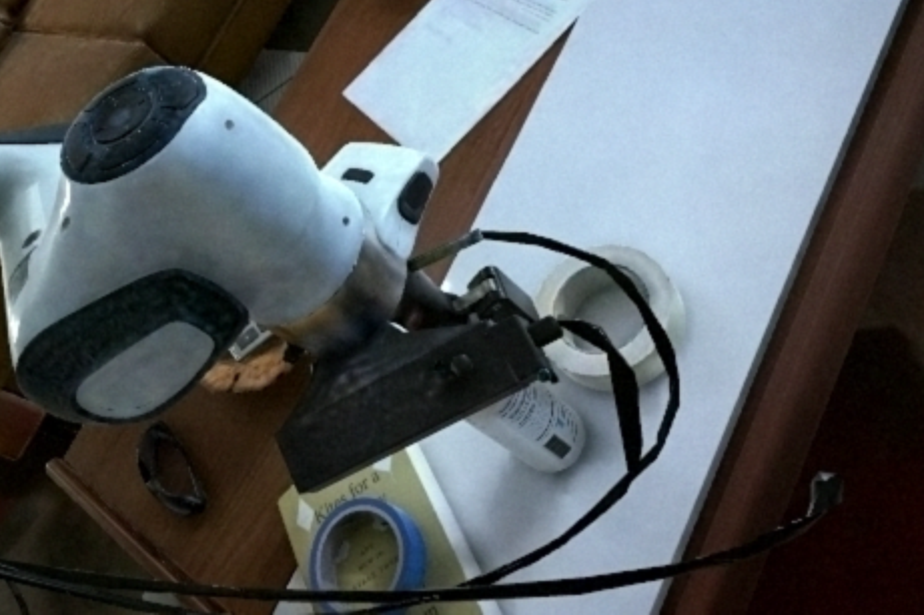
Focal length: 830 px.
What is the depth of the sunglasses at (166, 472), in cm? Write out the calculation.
Physical size ≈ 5.2 cm
Opposite edges: (146, 483), (192, 460)
Size in pixels = sqrt((192 - 146)^2 + (483 - 460)^2) = 51 px
Distance = focal length * physical size / size in pixels = 830 * 5.2 / 51 = 84.6 cm
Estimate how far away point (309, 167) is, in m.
0.398
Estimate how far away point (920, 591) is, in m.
0.823
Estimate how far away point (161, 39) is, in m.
1.525
